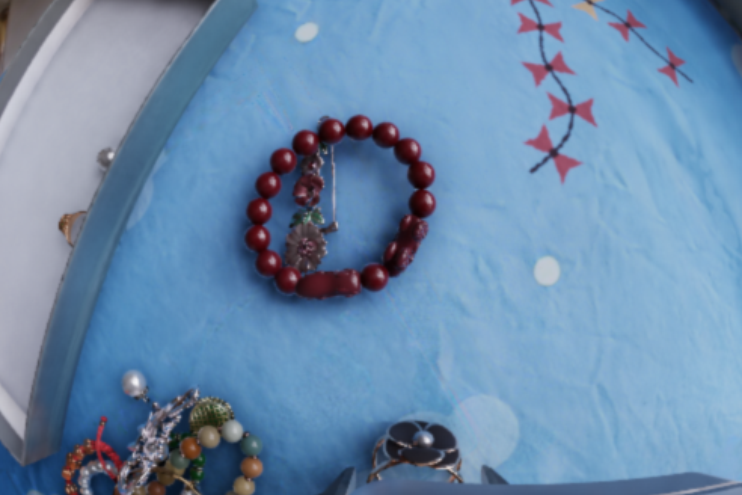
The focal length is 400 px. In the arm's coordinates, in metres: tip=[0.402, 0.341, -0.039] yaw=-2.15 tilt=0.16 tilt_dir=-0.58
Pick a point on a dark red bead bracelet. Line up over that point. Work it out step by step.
Dark red bead bracelet: pixel (409, 157)
Going straight down, the gripper lands at: (417, 463)
Offset right in the picture: about -0.004 m
Offset up in the picture: about 0.134 m
Picture right, in the arm's axes = (cos(yaw), sin(yaw)) = (cos(-2.15), sin(-2.15)) = (-0.547, -0.837)
Picture up, in the arm's axes = (-sin(yaw), cos(yaw)) = (0.837, -0.547)
Move = offset right * picture right + offset up * picture up = -0.004 * (-0.547, -0.837) + 0.134 * (0.837, -0.547) = (0.114, -0.070) m
Goal = tip + move = (0.402, 0.341) + (0.114, -0.070) = (0.516, 0.271) m
Distance to move = sqrt(0.114^2 + (-0.070)^2) = 0.134 m
Lined up already (within 0.02 m)? 0.134 >= 0.02, so no
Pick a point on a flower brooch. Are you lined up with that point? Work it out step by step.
Flower brooch: pixel (303, 243)
Going straight down, the gripper lands at: (417, 463)
Offset right in the picture: about -0.049 m
Offset up in the picture: about 0.098 m
Picture right, in the arm's axes = (cos(yaw), sin(yaw)) = (cos(-2.15), sin(-2.15)) = (-0.547, -0.837)
Picture up, in the arm's axes = (-sin(yaw), cos(yaw)) = (0.837, -0.547)
Move = offset right * picture right + offset up * picture up = -0.049 * (-0.547, -0.837) + 0.098 * (0.837, -0.547) = (0.109, -0.013) m
Goal = tip + move = (0.402, 0.341) + (0.109, -0.013) = (0.511, 0.328) m
Distance to move = sqrt(0.109^2 + (-0.013)^2) = 0.110 m
Lined up (within 0.02 m)? 0.110 >= 0.02, so no
